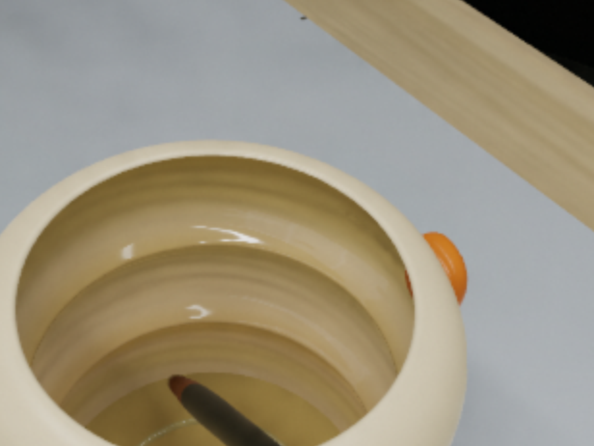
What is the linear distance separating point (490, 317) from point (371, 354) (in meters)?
0.079

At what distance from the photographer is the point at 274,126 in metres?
0.358

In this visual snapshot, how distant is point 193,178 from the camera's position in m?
0.220

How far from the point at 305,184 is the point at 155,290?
56 millimetres

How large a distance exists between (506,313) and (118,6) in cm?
22.0

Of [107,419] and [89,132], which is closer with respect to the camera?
[107,419]

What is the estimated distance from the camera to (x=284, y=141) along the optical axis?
0.353 metres

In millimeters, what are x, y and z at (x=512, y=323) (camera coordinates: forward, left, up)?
(300, -72, -34)

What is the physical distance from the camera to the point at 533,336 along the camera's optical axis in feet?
0.973

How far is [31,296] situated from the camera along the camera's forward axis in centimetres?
20.3

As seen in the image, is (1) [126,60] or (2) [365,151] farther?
(1) [126,60]

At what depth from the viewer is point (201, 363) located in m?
0.272

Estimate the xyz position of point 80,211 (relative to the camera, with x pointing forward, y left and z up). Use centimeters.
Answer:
(21.0, 5.1, 0.2)

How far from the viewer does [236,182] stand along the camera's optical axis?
22.1 cm

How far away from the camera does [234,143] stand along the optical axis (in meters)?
0.204

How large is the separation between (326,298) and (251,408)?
48mm
